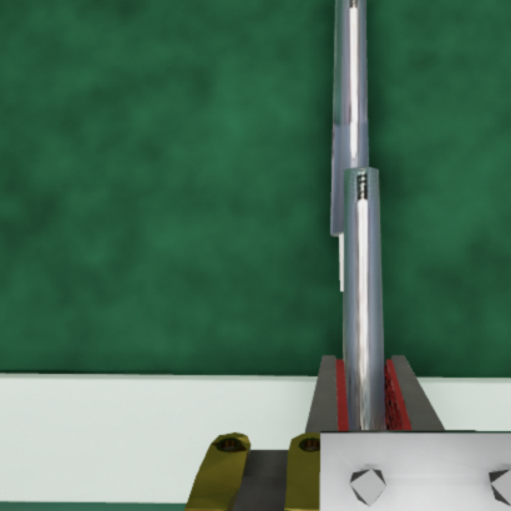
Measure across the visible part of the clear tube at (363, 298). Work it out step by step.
True span ≈ 1.4 cm
Opposite edges: (342, 299), (382, 298)
Span in pixels = √((382 − 342)² + (299 − 298)²) = 40 px
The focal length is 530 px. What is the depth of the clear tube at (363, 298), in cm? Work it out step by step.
Depth = focal length × true span / span in pixels = 530 × 1.4 / 40 = 18.6 cm
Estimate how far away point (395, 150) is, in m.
0.229
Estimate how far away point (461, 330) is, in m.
0.218
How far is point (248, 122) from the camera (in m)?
0.231
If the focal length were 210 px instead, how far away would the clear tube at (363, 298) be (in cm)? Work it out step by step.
Depth = focal length × true span / span in pixels = 210 × 1.4 / 40 = 7.3 cm
